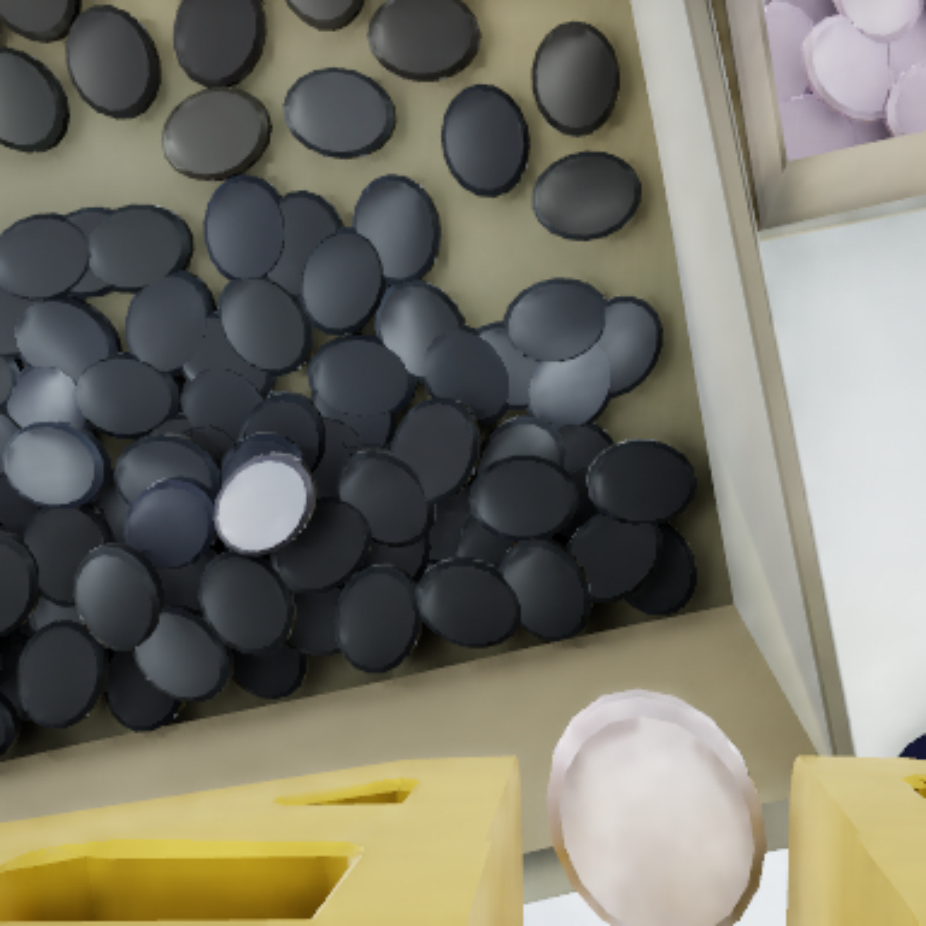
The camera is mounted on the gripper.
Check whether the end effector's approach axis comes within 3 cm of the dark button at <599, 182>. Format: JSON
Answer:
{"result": true}
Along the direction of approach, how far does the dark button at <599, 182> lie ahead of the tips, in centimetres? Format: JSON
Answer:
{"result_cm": 10.8}
